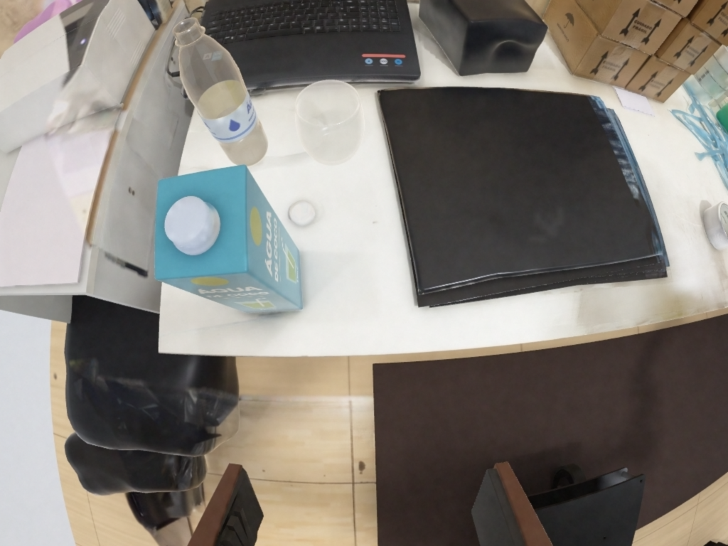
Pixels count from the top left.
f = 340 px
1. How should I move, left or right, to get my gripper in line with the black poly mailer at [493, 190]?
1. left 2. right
2
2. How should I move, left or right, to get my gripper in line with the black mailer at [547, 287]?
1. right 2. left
1
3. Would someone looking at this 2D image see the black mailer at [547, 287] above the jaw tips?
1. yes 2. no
1
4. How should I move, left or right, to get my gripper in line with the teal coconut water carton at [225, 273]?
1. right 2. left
2
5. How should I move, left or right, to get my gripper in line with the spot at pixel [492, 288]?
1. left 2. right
2
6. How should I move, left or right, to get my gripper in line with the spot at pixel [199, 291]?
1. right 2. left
2
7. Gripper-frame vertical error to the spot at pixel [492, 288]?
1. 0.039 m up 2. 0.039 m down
2
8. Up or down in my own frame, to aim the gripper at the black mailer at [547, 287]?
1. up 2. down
2
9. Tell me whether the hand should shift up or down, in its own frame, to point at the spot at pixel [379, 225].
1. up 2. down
1
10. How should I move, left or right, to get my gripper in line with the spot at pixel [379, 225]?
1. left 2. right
2
